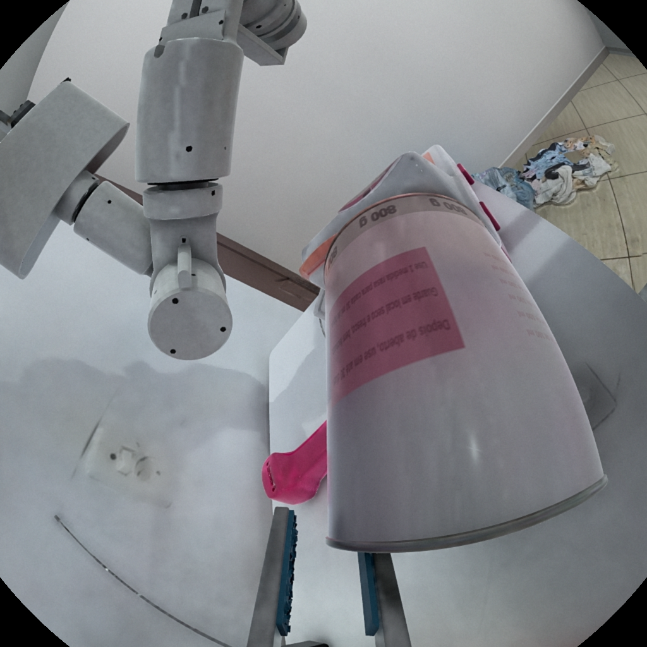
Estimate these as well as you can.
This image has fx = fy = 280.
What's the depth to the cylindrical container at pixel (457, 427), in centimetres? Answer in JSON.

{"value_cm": 7.0}

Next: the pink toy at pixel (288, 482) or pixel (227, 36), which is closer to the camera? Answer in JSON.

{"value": "pixel (227, 36)"}

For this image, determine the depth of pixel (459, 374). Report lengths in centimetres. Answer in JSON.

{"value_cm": 7.9}

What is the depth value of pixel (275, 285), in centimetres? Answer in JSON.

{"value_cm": 141.9}

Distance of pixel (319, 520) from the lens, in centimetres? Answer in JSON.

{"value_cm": 25.0}

